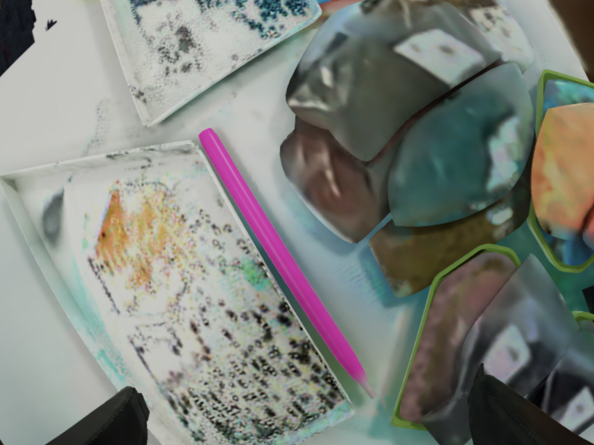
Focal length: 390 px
Question: how much do we translate the arm in the plane normal to the approach direction to target the grey-brown packet at (x=384, y=57)
Answer: I'd say 2.8 cm to the right and 8.0 cm up.

Question: how much do we translate the arm in the plane normal to the approach direction to target the spot at (x=590, y=130)
Answer: I'd say 11.0 cm to the right and 6.0 cm up.

Question: To get my fingers lined up with the translucent grey packet at (x=509, y=344), which way and how far do I move sideways?
Answer: Approximately 7.4 cm to the right.

Question: Going 5 cm along the direction the fingers point: short of the translucent grey packet at (x=509, y=344) still?
Answer: No

